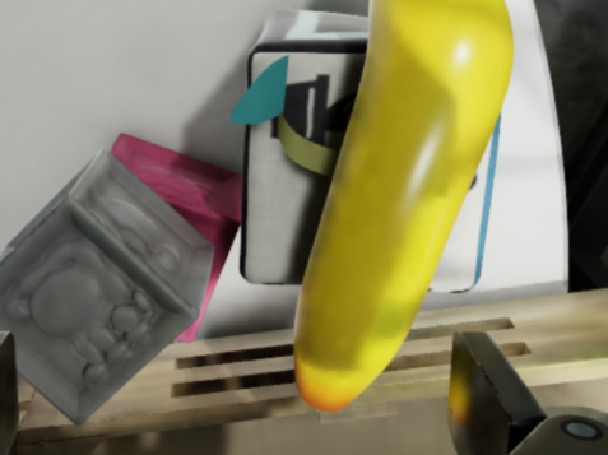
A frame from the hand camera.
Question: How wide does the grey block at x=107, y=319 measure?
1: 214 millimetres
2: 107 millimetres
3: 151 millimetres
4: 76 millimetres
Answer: 4: 76 millimetres

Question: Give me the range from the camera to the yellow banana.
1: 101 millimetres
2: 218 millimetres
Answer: 2: 218 millimetres

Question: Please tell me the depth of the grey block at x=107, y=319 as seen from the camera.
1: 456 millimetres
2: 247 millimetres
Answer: 2: 247 millimetres

